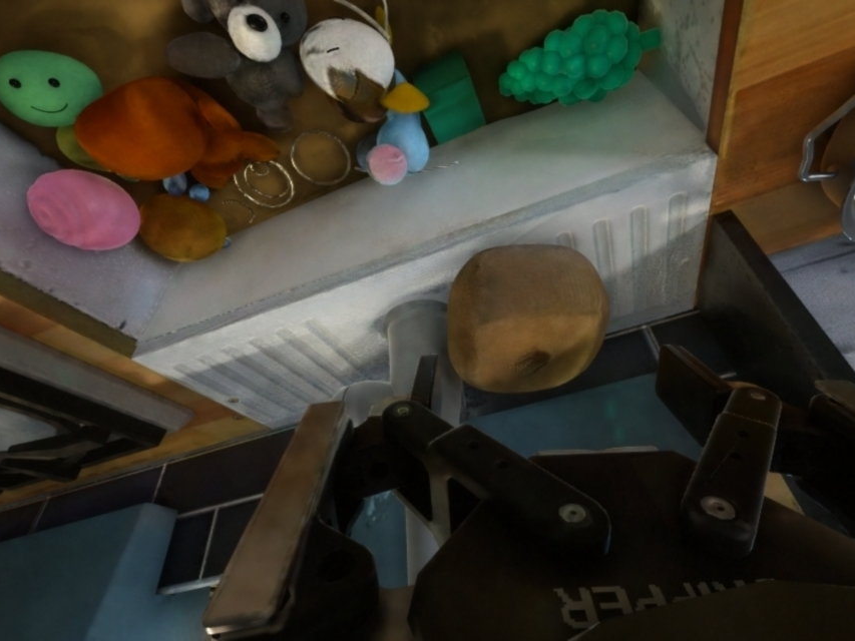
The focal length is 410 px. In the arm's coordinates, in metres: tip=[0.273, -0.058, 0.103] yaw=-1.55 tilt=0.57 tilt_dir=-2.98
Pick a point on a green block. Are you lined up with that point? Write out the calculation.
Green block: at (447, 81)
Spot straight below the gripper: (541, 346)
Gap right in the image ~ -0.025 m
Gap up in the image ~ 0.054 m
Image right, in the arm's axes = (cos(yaw), sin(yaw)) = (cos(-1.55), sin(-1.55)) = (0.021, -1.000)
Image up, in the arm's axes = (-sin(yaw), cos(yaw)) = (1.000, 0.021)
Move = gap right * image right + gap up * image up = -0.025 * (0.021, -1.000) + 0.054 * (1.000, 0.021) = (0.053, 0.026) m
Target = tip + move = (0.273, -0.058) + (0.053, 0.026) = (0.326, -0.032) m
Length of the move = sqrt(0.053**2 + 0.026**2) = 0.059 m
Lined up (within 0.02 m)? 0.059 >= 0.02, so no
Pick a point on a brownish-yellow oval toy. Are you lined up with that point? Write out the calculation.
Brownish-yellow oval toy: at (182, 223)
Spot straight below the gripper: (541, 346)
Gap right in the image ~ -0.184 m
Gap up in the image ~ -0.007 m (as if seen from straight overhead; perspective puts the point's pixel above the landing spot)
Image right, in the arm's axes = (cos(yaw), sin(yaw)) = (cos(-1.55), sin(-1.55)) = (0.021, -1.000)
Image up, in the arm's axes = (-sin(yaw), cos(yaw)) = (1.000, 0.021)
Move = gap right * image right + gap up * image up = -0.184 * (0.021, -1.000) + (-0.007) * (1.000, 0.021) = (-0.011, 0.184) m
Target = tip + move = (0.273, -0.058) + (-0.011, 0.184) = (0.262, 0.126) m
Length of the move = sqrt((-0.011)**2 + 0.184**2) = 0.184 m
Lined up (within 0.02 m)? 0.184 >= 0.02, so no
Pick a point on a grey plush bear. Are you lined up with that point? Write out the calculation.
Grey plush bear: at (255, 73)
Spot straight below the gripper: (541, 346)
Gap right in the image ~ -0.112 m
Gap up in the image ~ 0.069 m
Image right, in the arm's axes = (cos(yaw), sin(yaw)) = (cos(-1.55), sin(-1.55)) = (0.021, -1.000)
Image up, in the arm's axes = (-sin(yaw), cos(yaw)) = (1.000, 0.021)
Move = gap right * image right + gap up * image up = -0.112 * (0.021, -1.000) + 0.069 * (1.000, 0.021) = (0.067, 0.113) m
Target = tip + move = (0.273, -0.058) + (0.067, 0.113) = (0.340, 0.055) m
Length of the move = sqrt(0.067**2 + 0.113**2) = 0.131 m
Lined up (within 0.02 m)? 0.131 >= 0.02, so no
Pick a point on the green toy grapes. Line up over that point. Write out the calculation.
Green toy grapes: at (586, 65)
Spot straight below the gripper: (541, 346)
Gap right in the image ~ 0.046 m
Gap up in the image ~ 0.060 m
Image right, in the arm's axes = (cos(yaw), sin(yaw)) = (cos(-1.55), sin(-1.55)) = (0.021, -1.000)
Image up, in the arm's axes = (-sin(yaw), cos(yaw)) = (1.000, 0.021)
Move = gap right * image right + gap up * image up = 0.046 * (0.021, -1.000) + 0.060 * (1.000, 0.021) = (0.061, -0.045) m
Target = tip + move = (0.273, -0.058) + (0.061, -0.045) = (0.334, -0.103) m
Length of the move = sqrt(0.061**2 + (-0.045)**2) = 0.076 m
Lined up before the move (within 0.02 m)? 0.076 >= 0.02, so no
